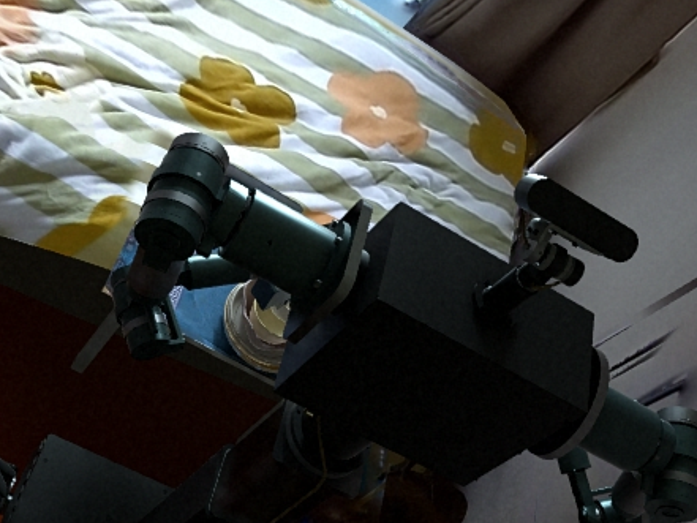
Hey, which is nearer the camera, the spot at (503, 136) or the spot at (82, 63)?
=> the spot at (82, 63)
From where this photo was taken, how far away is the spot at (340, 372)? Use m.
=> around 1.39 meters
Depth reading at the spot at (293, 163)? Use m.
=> around 2.70 meters
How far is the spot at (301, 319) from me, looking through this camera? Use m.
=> around 1.35 meters
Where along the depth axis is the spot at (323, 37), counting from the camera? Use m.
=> around 2.97 meters
